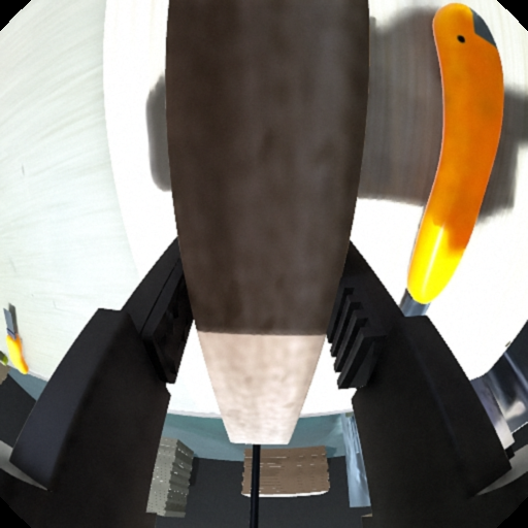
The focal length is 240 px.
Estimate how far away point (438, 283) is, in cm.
9.9
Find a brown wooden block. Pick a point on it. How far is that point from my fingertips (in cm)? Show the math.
Where the fingertips would meet: at (263, 255), depth ≈ 6.8 cm
Brown wooden block: at (257, 191), depth ≈ 3.7 cm
Forward = object depth − fingertip depth = 3.7 − 6.8 = -3.1 cm
Right of the fingertips ≈ -0.1 cm
Down from the fingertips ≈ -0.9 cm
Distance = √(forward² + right² + down²) = √((-3.1)² + (-0.1)² + (-0.9)²) = 3.2 cm
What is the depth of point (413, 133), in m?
0.078
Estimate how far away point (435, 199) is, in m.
0.085
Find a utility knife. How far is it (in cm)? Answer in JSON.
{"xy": [463, 128], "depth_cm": 6.1}
